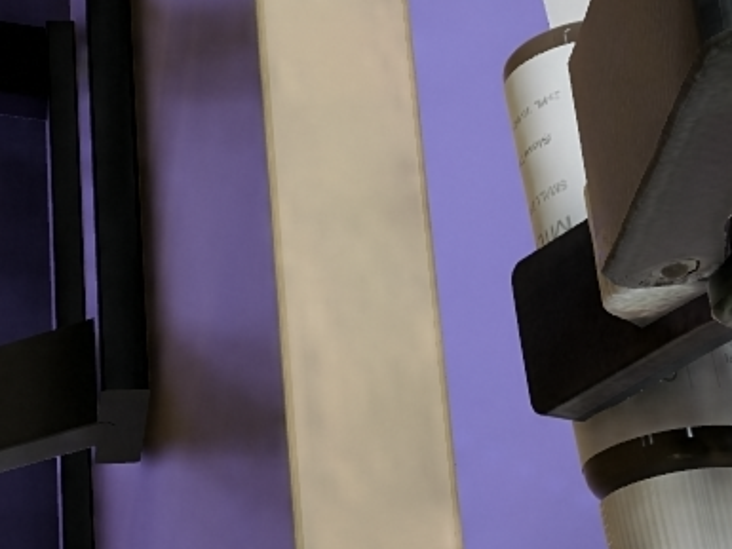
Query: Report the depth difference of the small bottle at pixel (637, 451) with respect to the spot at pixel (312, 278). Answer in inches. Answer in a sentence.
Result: The front-to-back separation from the spot at pixel (312, 278) back to the small bottle at pixel (637, 451) is 6.3 inches.
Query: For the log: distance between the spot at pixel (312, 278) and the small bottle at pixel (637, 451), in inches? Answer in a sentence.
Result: As the crow flies, the spot at pixel (312, 278) to the small bottle at pixel (637, 451) is 6.5 inches.
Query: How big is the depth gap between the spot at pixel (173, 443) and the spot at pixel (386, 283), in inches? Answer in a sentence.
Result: With the spot at pixel (386, 283) set to zero depth, the spot at pixel (173, 443) sits at 3.2 inches.
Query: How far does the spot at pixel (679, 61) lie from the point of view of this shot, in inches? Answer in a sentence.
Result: The spot at pixel (679, 61) appears at a camera distance of 9.1 inches.
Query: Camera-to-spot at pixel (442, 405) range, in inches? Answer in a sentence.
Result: Measured from the camera, the spot at pixel (442, 405) is 5.9 inches away.
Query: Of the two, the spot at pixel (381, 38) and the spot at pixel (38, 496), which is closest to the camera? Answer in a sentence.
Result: Between the spot at pixel (38, 496) and the spot at pixel (381, 38), the nearer to the camera turns out to be the spot at pixel (381, 38).
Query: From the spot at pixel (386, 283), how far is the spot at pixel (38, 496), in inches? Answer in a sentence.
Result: The distance from the spot at pixel (386, 283) to the spot at pixel (38, 496) is 10.8 inches.
